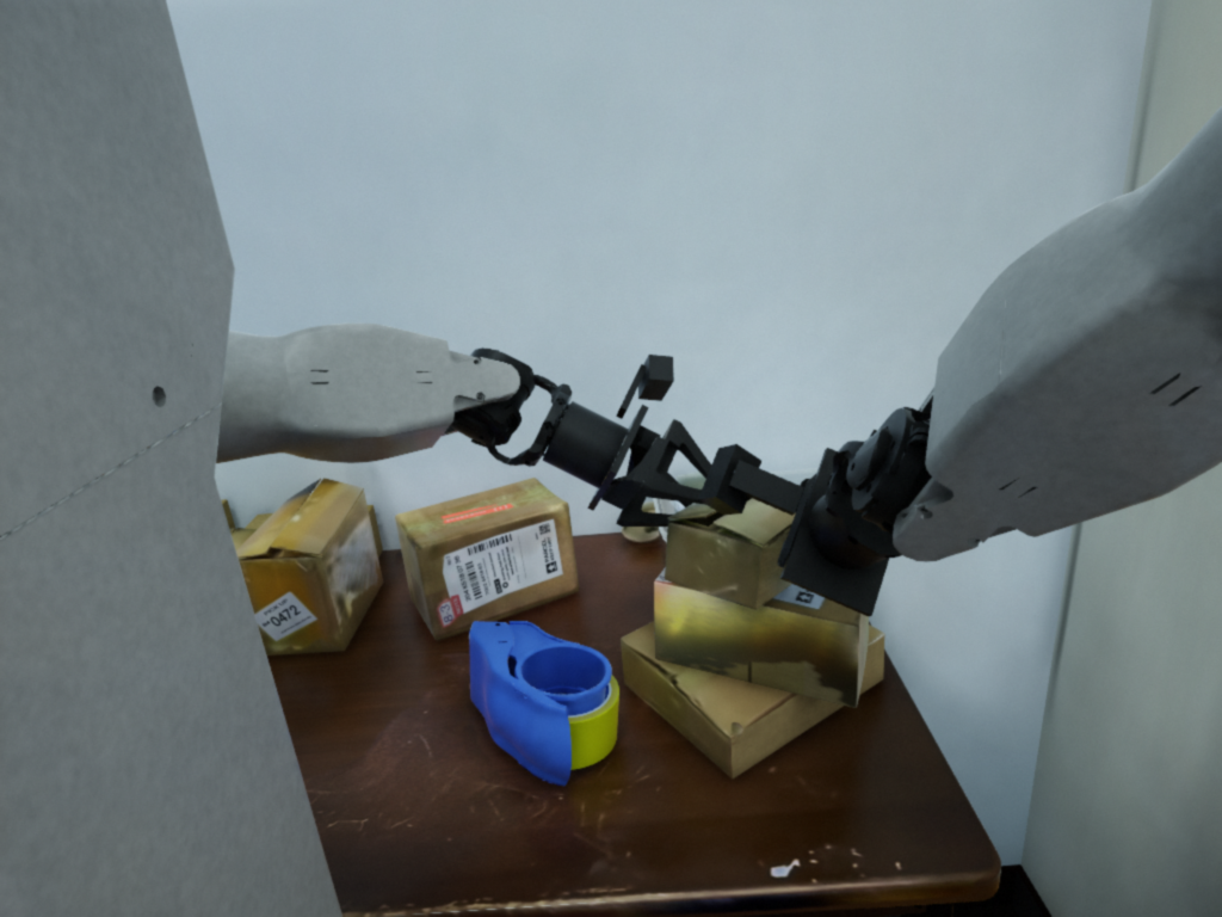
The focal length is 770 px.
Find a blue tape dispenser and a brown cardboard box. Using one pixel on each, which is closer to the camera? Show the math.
Blue tape dispenser: at (574, 711), depth ≈ 62.2 cm
Brown cardboard box: at (486, 562), depth ≈ 82.6 cm
Depths: 62.2 < 82.6
Closer to the camera: blue tape dispenser
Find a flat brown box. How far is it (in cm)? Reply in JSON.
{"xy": [698, 705], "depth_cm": 62.9}
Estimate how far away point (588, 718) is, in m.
0.617
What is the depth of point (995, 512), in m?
0.361
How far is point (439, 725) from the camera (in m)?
0.702
